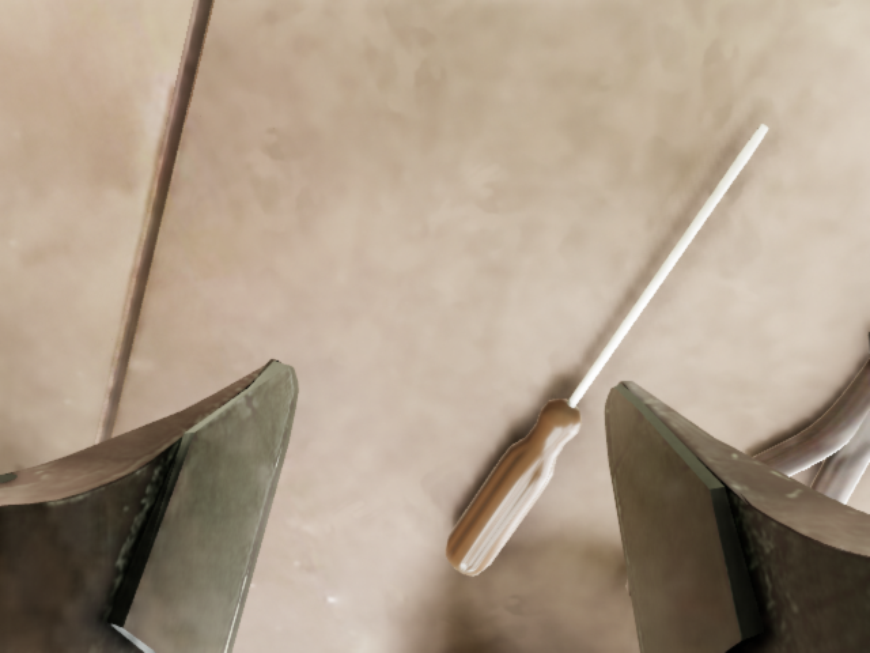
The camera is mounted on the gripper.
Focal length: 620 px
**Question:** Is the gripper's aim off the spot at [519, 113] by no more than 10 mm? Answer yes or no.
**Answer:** No.

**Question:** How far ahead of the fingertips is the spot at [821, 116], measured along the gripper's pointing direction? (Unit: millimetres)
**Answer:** Roughly 85 mm.

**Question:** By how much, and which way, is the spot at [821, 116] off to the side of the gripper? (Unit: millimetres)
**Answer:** Roughly 105 mm to the right.

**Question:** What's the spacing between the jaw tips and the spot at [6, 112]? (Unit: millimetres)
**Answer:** 171 mm from the fingertips.

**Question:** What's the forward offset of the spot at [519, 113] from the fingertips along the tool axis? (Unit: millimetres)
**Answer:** Roughly 86 mm.

